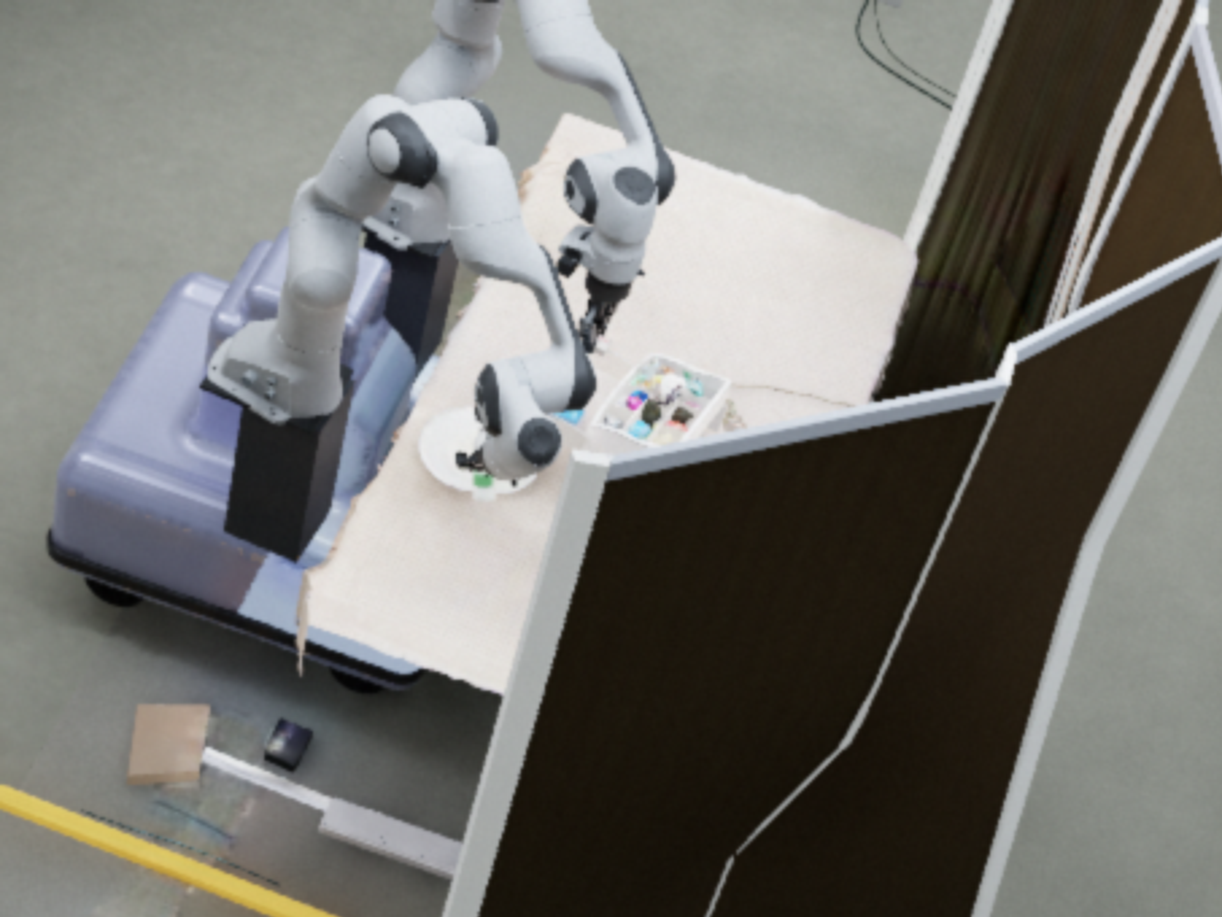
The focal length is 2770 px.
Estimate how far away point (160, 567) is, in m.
4.96
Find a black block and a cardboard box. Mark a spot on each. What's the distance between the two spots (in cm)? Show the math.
Black block: pixel (292, 748), depth ≈ 500.0 cm
Cardboard box: pixel (157, 759), depth ≈ 491.3 cm
Gap across the image ≈ 22.7 cm
Depth gap = 500.0 - 491.3 = 8.7 cm
Distance = √(gap across the image² + depth gap²) = √(22.7² + 8.7²) = 24.3 cm
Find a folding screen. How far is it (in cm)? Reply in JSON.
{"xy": [737, 632], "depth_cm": 364.2}
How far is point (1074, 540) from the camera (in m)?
4.20
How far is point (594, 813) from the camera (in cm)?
384.5
